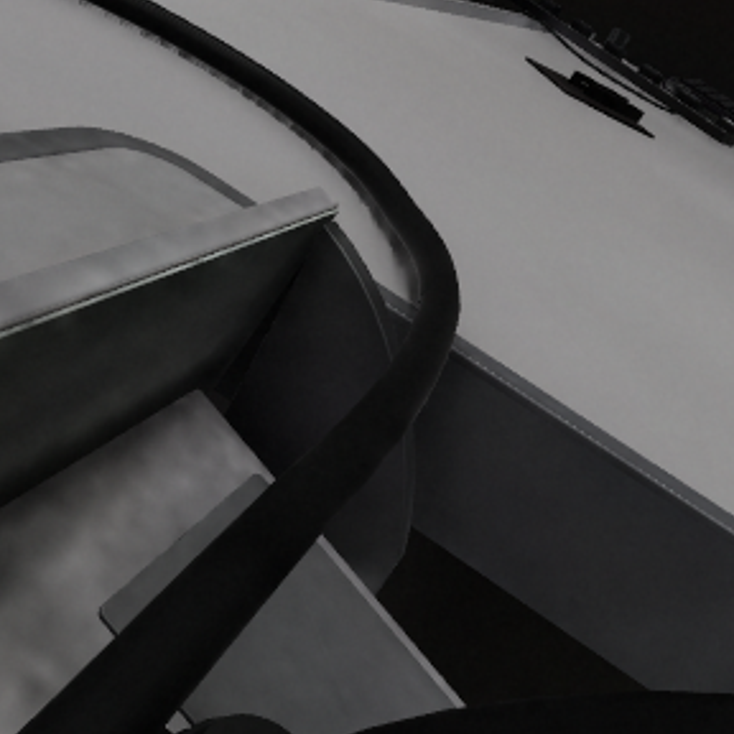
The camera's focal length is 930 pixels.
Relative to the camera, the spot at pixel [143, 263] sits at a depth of 105 mm.
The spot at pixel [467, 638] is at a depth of 1344 mm.
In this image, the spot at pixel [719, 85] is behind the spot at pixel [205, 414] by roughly 1640 mm.
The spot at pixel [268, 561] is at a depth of 79 mm.
